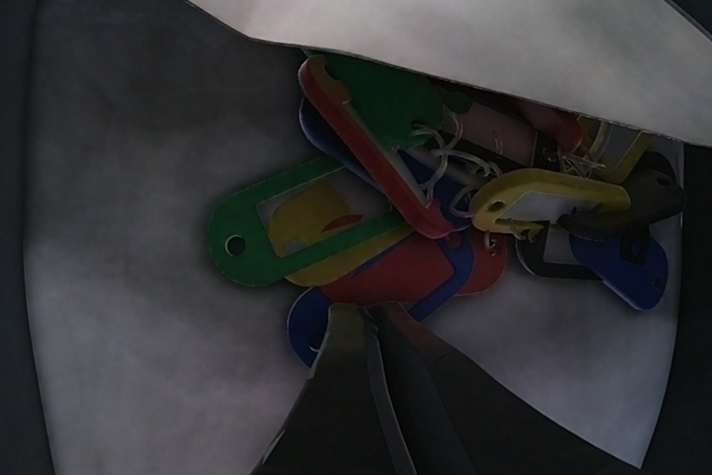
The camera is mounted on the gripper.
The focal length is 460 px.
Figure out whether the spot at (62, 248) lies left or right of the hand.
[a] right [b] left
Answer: b
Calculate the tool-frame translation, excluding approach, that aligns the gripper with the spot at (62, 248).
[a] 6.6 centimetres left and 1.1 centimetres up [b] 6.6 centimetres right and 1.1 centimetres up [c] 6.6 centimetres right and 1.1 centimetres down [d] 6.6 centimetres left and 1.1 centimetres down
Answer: a
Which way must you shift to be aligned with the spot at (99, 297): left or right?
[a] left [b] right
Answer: a
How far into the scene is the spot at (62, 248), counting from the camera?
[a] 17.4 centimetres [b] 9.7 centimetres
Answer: b
